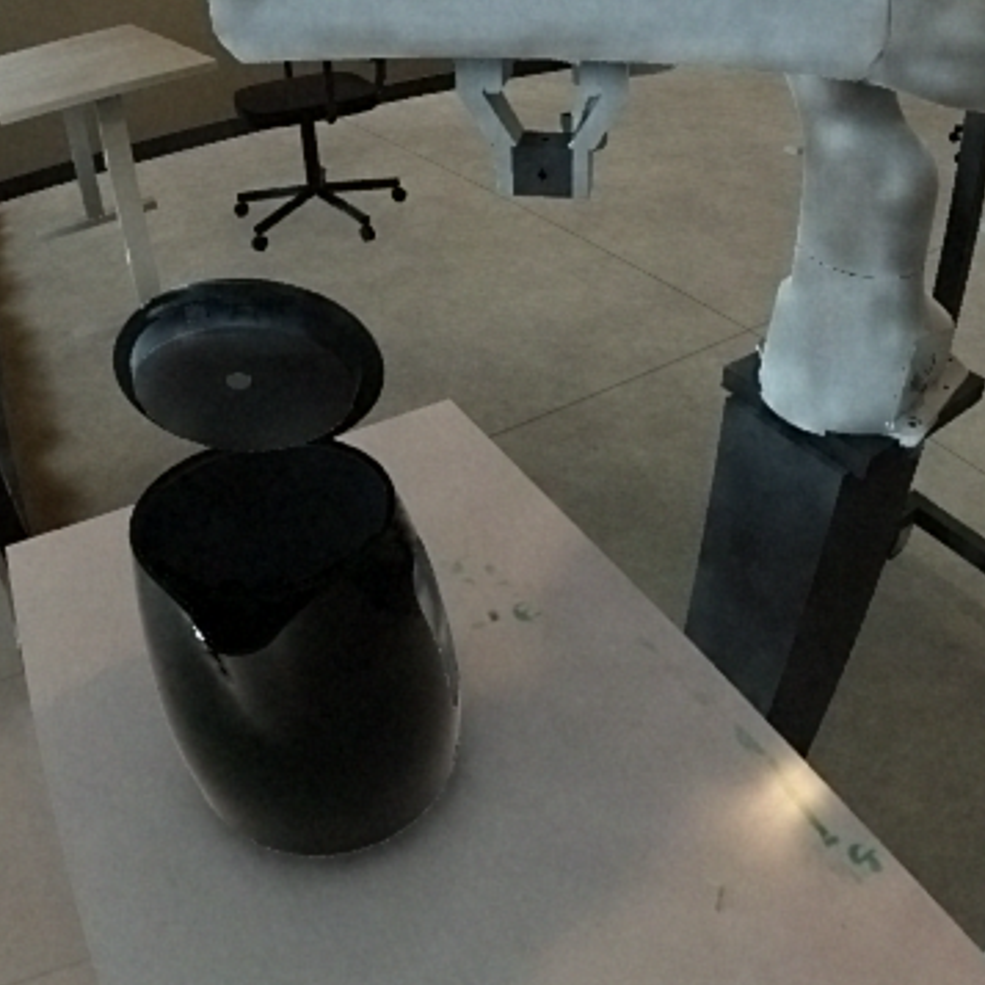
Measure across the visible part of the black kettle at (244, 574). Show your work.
True size ≈ 12.2 cm
Edge pixels: (137, 601), (416, 531)
Size in pixels = √((416 − 137)² + (601 − 531)²) = 288 px
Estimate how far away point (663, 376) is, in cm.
212.2
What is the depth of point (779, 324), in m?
0.712
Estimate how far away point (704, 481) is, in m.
1.779
